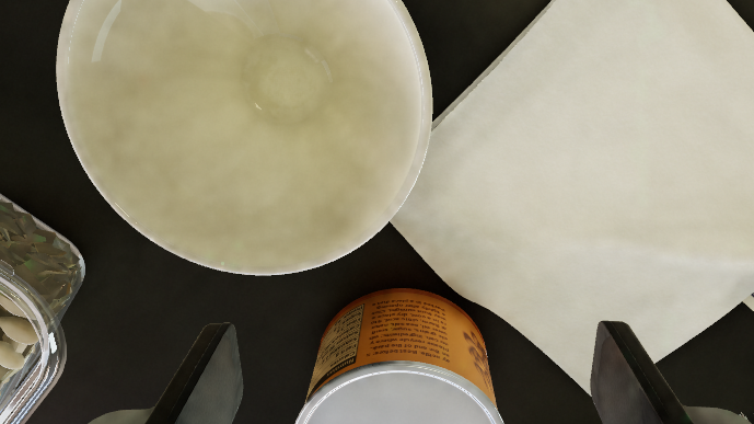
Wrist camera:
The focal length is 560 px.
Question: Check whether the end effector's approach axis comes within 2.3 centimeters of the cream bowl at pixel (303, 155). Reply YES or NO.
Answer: NO

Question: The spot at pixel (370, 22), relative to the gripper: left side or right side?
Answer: Left

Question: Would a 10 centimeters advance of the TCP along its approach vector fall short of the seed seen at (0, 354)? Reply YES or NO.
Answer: NO

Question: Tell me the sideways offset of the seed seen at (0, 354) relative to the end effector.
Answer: Left: 16.3 centimeters

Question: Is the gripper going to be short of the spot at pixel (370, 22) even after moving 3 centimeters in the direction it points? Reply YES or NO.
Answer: YES

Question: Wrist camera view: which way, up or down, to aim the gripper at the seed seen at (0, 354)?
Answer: Down

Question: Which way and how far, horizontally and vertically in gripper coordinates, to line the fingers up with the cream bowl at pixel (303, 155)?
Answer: Left: 4.5 centimeters and up: 2.2 centimeters

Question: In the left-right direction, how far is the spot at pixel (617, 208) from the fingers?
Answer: Right: 8.9 centimeters

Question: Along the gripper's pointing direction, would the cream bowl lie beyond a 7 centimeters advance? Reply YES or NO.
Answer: YES

